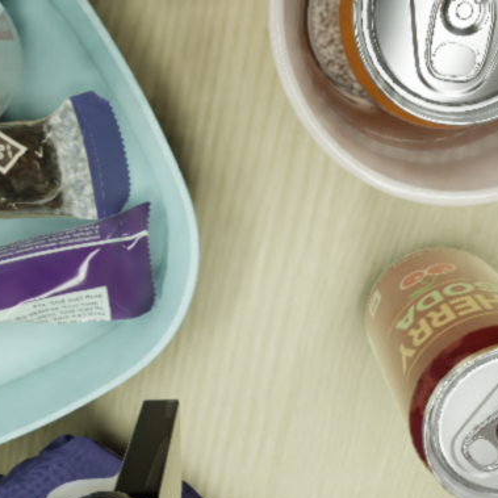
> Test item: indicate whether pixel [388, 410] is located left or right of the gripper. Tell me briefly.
Should be right.
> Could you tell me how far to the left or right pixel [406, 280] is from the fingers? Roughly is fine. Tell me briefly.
Should be 0.03 m right.
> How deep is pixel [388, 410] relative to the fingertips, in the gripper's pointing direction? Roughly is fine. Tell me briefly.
About 0.15 m.
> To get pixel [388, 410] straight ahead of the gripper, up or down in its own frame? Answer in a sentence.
The gripper should go down.
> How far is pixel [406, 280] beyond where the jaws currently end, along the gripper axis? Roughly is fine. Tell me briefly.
Looks like 0.12 m.
